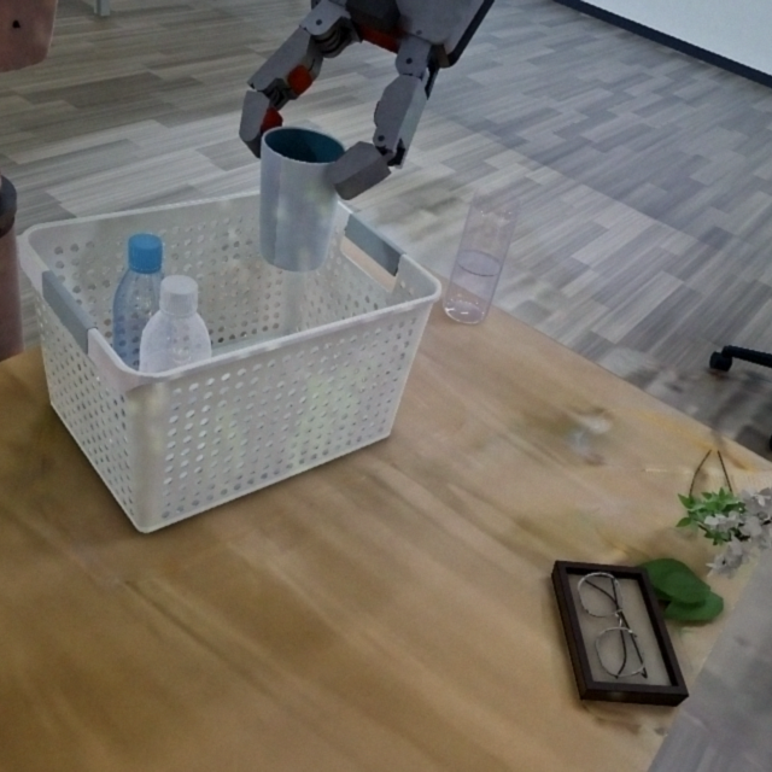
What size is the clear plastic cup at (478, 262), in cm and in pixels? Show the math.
Physical size ≈ 19.4 cm
Edge pixels: (462, 321), (500, 188)
Size in pixels = √((500 - 462)² + (321 - 188)²) = 138 px
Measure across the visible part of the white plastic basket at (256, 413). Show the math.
Physical size ≈ 40.2 cm
Edge pixels: (48, 388), (432, 303)
Size in pixels = √((432 - 48)² + (388 - 303)²) = 393 px
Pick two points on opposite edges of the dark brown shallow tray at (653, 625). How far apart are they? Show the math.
Physical size ≈ 14.7 cm
Edge pixels: (603, 564), (635, 703)
Size in pixels = √((635 - 603)² + (703 - 564)²) = 143 px
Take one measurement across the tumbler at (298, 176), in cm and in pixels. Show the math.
Physical size ≈ 13.5 cm
Edge pixels: (283, 268), (307, 127)
Size in pixels = √((307 - 283)² + (268 - 127)²) = 143 px
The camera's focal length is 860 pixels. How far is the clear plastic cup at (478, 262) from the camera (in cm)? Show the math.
Distance from the camera = focal length × physical size / size in pixels = 860 × 19.4 / 138 = 120.9 cm
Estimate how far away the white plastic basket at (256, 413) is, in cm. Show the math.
Distance from the camera = focal length × physical size / size in pixels = 860 × 40.2 / 393 = 88.0 cm
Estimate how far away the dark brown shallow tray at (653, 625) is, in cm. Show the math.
Distance from the camera = focal length × physical size / size in pixels = 860 × 14.7 / 143 = 88.4 cm
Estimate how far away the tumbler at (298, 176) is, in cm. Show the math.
Distance from the camera = focal length × physical size / size in pixels = 860 × 13.5 / 143 = 81.2 cm
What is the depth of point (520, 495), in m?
0.98
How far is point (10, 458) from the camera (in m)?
0.86
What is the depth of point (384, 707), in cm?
74.0
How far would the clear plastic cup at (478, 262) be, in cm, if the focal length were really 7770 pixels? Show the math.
Distance from the camera = focal length × physical size / size in pixels = 7770 × 19.4 / 138 = 1092.3 cm
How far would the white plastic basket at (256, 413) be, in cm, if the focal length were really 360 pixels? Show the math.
Distance from the camera = focal length × physical size / size in pixels = 360 × 40.2 / 393 = 36.8 cm
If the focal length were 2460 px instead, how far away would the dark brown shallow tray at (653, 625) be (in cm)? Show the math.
Distance from the camera = focal length × physical size / size in pixels = 2460 × 14.7 / 143 = 252.9 cm
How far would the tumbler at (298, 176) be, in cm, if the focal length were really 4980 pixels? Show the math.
Distance from the camera = focal length × physical size / size in pixels = 4980 × 13.5 / 143 = 470.1 cm
